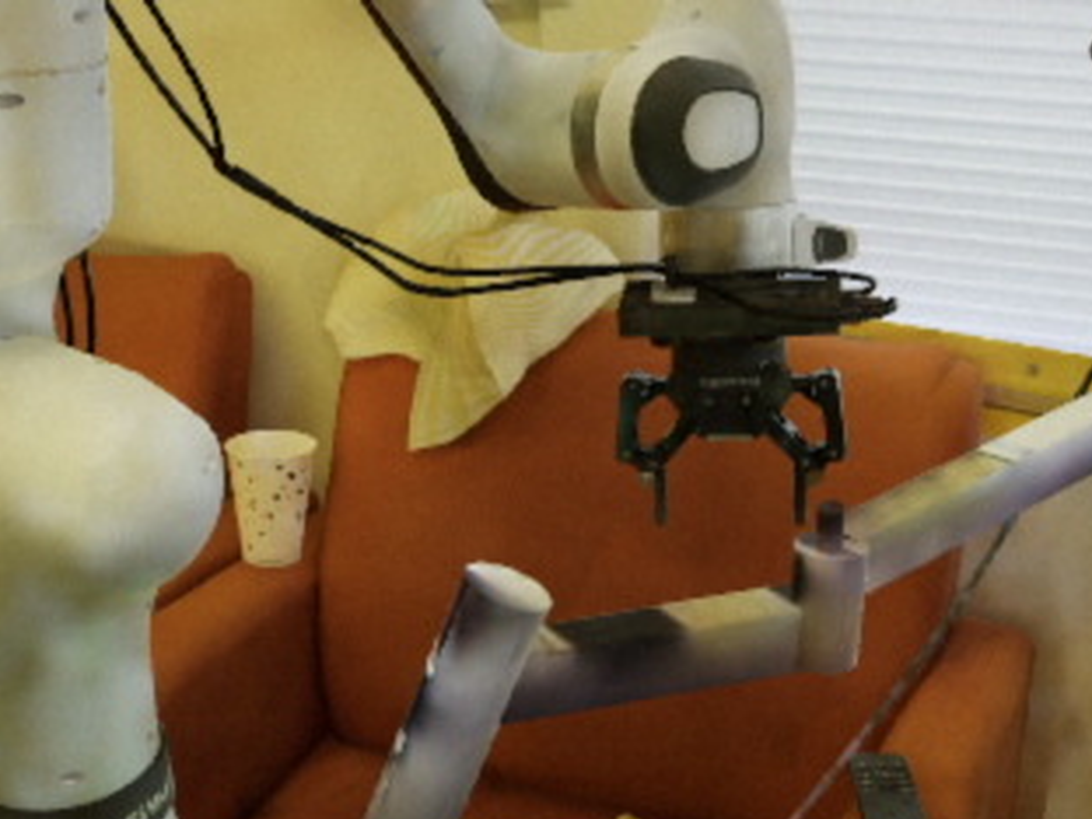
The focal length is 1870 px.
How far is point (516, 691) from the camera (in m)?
0.694
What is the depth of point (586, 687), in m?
0.701
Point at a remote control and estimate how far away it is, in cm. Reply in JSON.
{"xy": [883, 775], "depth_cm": 140.1}
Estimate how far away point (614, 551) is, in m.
1.663
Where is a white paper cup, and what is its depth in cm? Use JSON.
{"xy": [278, 491], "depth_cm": 175.7}
